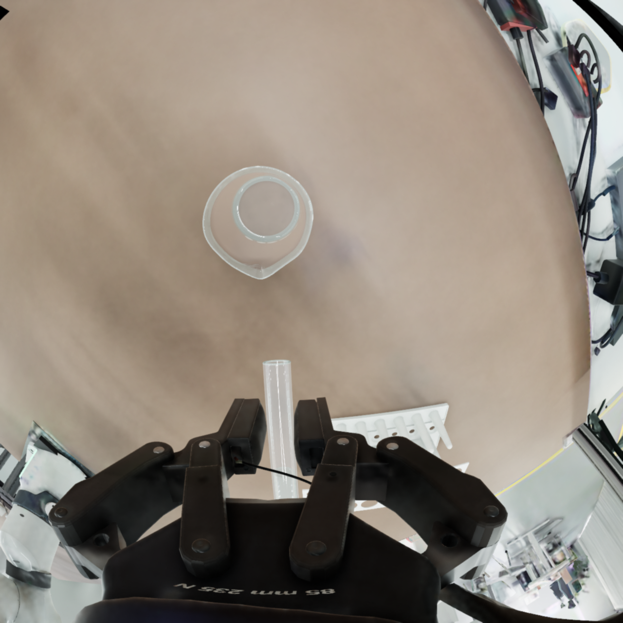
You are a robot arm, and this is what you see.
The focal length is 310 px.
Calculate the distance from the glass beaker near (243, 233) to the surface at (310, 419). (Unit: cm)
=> Just about 20.9 centimeters.
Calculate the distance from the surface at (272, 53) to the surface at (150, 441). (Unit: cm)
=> Just about 54.0 centimeters.
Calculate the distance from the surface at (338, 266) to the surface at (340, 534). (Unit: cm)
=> Just about 28.4 centimeters.
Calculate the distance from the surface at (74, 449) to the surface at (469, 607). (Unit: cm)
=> Just about 65.2 centimeters.
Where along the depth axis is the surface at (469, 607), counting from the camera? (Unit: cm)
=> Depth: 3.5 centimeters.
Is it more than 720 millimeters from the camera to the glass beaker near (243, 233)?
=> no
